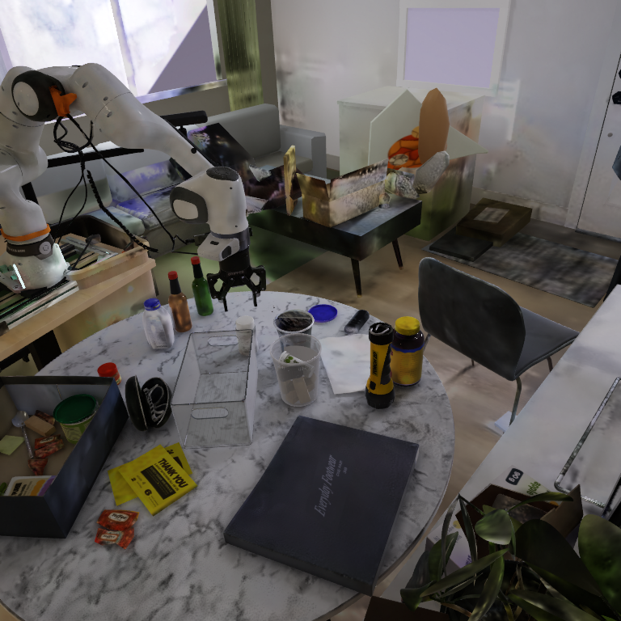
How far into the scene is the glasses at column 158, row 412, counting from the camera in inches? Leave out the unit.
45.4
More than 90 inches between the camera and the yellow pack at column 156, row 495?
No.
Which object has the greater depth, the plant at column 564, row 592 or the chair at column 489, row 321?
chair
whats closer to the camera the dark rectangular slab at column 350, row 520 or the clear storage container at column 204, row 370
dark rectangular slab
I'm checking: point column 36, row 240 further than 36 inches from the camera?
Yes.
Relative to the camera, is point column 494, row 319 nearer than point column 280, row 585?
No.
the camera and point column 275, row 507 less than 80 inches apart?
Yes.
